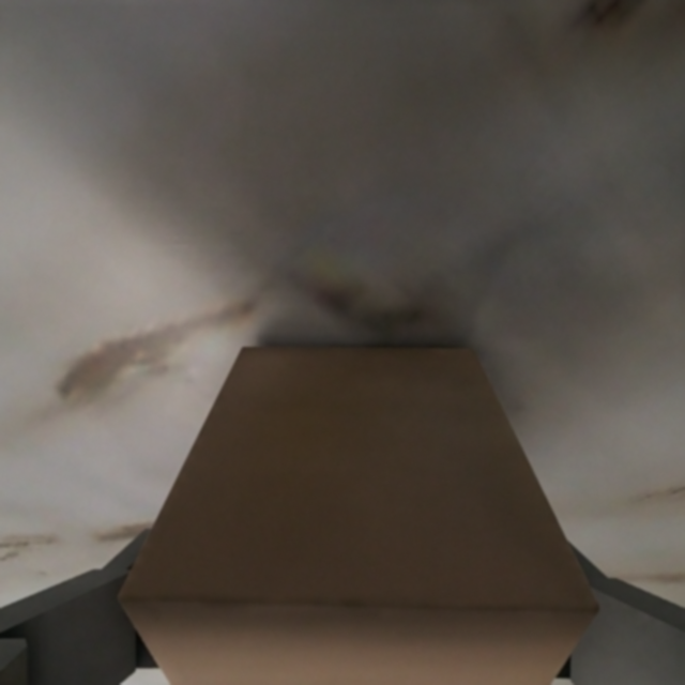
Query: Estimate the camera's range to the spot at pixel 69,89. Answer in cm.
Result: 7.3 cm.
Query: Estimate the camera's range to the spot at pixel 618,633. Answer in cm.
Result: 5.8 cm.
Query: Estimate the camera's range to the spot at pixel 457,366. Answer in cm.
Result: 8.9 cm.
